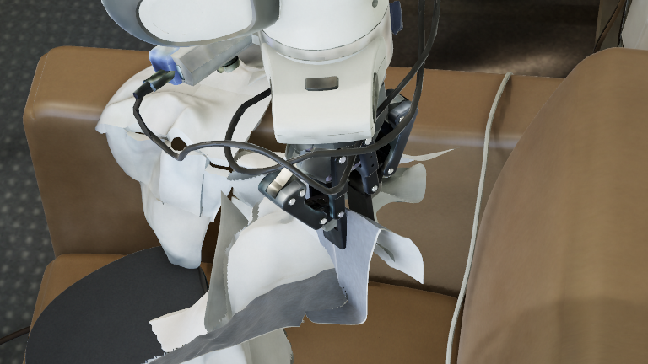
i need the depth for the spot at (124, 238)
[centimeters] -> about 227 cm
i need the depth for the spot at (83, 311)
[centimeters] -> about 211 cm
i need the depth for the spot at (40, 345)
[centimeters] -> about 209 cm
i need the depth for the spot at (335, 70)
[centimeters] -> about 121 cm
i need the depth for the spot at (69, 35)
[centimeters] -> about 313 cm
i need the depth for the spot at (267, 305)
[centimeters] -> about 149 cm
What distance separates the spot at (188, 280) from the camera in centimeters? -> about 212 cm
